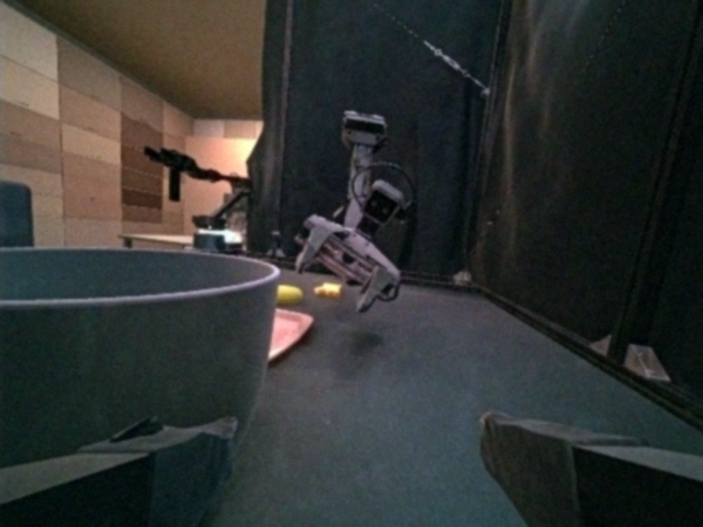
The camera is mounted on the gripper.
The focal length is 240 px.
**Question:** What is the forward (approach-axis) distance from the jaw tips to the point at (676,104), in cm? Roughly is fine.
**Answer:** 16 centimetres

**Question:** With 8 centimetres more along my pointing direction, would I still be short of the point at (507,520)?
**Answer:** no

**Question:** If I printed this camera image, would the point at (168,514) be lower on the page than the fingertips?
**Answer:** yes

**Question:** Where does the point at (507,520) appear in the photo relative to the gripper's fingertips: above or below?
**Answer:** below

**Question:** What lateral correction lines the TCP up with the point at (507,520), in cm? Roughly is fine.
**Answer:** right: 7 centimetres

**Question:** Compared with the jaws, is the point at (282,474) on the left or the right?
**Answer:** left

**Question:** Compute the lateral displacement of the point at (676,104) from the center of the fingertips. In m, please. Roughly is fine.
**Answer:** right: 0.34 metres

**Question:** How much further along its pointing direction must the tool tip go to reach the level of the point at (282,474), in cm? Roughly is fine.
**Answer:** 7 centimetres

